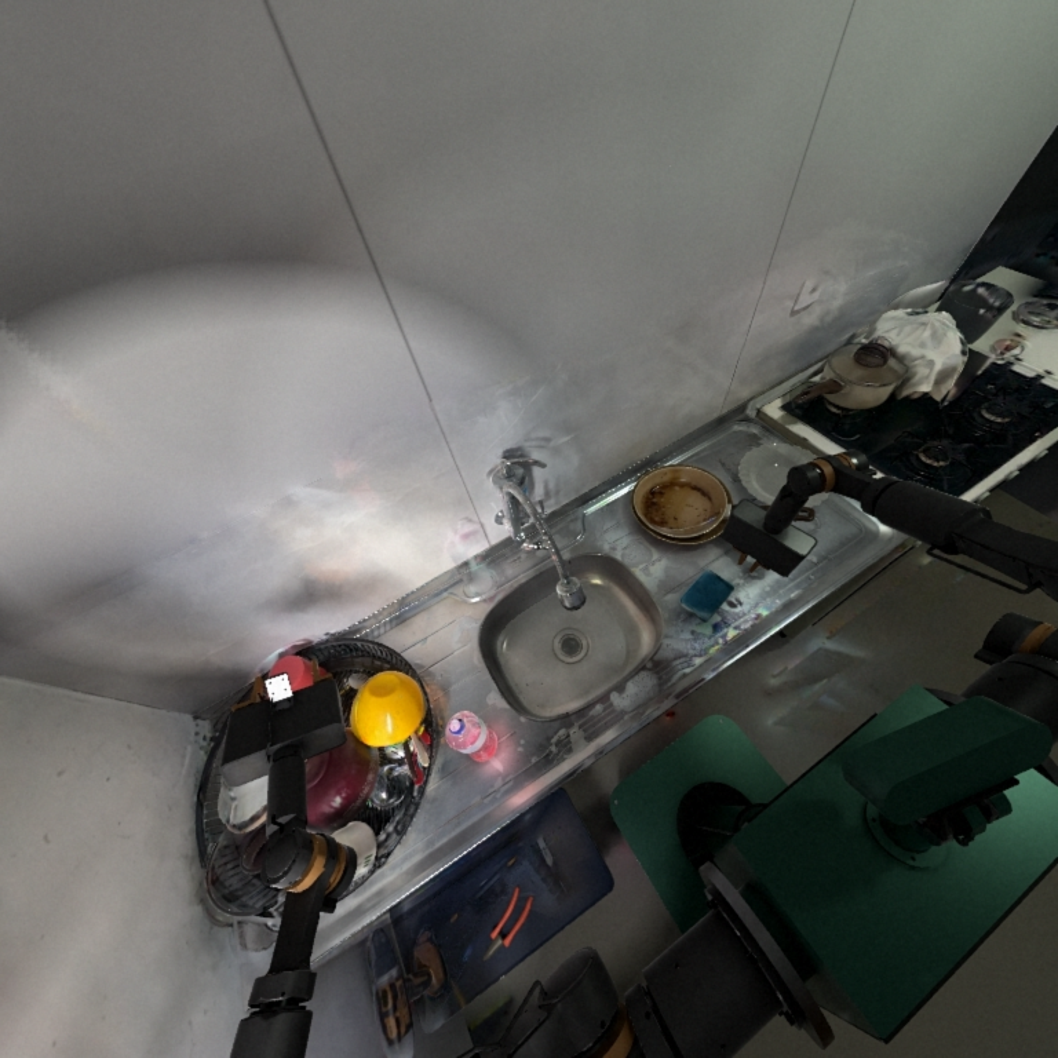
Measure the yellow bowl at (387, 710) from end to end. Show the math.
Actual size ~ 13.3 cm
Opposite edges: (362, 686), (410, 734)
Apparent size = sqrt((410 - 362)**2 + (734 - 686)**2) = 68 px
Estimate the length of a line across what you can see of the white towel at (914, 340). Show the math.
Actual size ~ 21.1 cm
Opposite edges: (911, 391), (916, 310)
Apparent size = sqrt((916 - 911)**2 + (391 - 310)**2) = 81 px
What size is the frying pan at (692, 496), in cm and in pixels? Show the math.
Actual size ~ 21.4 cm
Opposite edges: (645, 523), (716, 479)
Apparent size = sqrt((716 - 645)**2 + (523 - 479)**2) = 84 px
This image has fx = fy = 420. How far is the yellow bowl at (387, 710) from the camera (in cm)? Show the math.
Depth = focal length * actual size / apparent size = 420 * 13.3 / 68 = 82.1 cm
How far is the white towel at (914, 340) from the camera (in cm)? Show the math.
Depth = focal length * actual size / apparent size = 420 * 21.1 / 81 = 109.4 cm
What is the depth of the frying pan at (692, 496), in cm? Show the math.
Depth = focal length * actual size / apparent size = 420 * 21.4 / 84 = 107.0 cm
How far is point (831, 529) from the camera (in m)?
1.02
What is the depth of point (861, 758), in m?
0.37
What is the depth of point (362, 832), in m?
0.76
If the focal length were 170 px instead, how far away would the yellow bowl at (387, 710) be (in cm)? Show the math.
Depth = focal length * actual size / apparent size = 170 * 13.3 / 68 = 33.2 cm
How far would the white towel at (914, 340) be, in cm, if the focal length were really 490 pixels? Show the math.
Depth = focal length * actual size / apparent size = 490 * 21.1 / 81 = 127.6 cm
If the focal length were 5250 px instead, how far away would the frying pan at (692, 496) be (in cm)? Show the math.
Depth = focal length * actual size / apparent size = 5250 * 21.4 / 84 = 1337.5 cm
